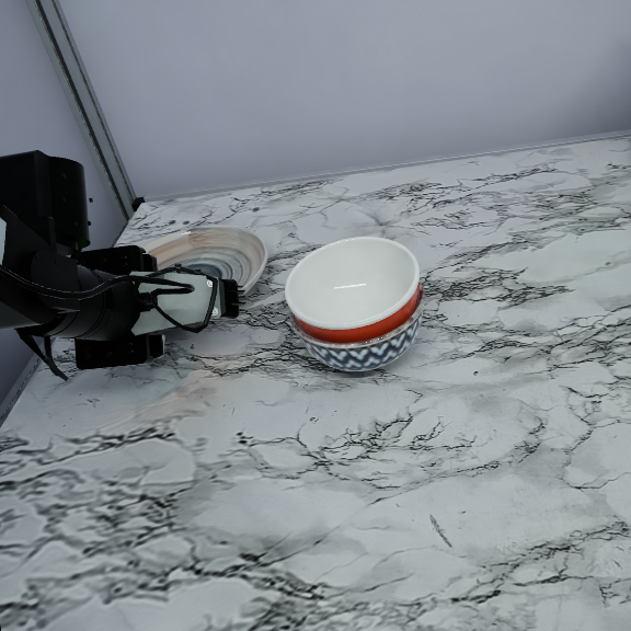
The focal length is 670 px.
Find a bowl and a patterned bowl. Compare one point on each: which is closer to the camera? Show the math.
Bowl: at (365, 280), depth ≈ 63.3 cm
Patterned bowl: at (354, 353), depth ≈ 55.3 cm
Depths: 55.3 < 63.3
Answer: patterned bowl
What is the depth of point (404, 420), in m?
0.552
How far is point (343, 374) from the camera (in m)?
0.611
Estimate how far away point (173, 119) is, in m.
0.960
